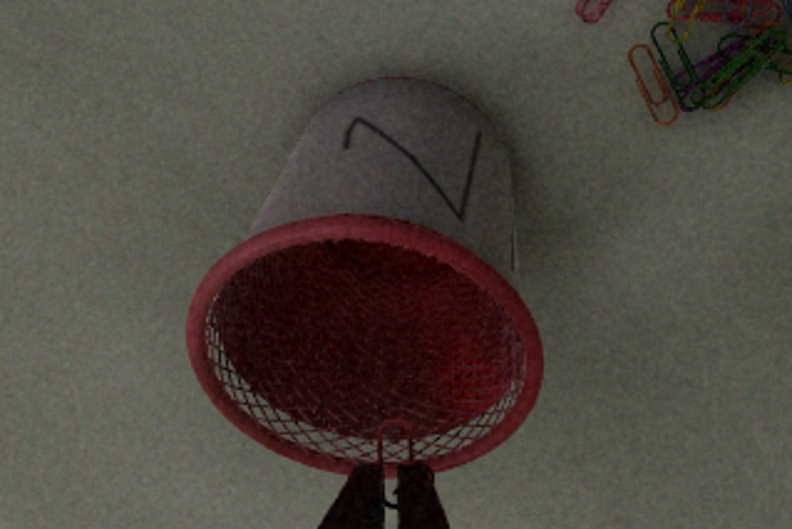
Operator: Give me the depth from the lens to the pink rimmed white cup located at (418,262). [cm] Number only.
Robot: 26.7
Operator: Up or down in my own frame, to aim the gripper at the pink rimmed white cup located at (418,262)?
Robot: down
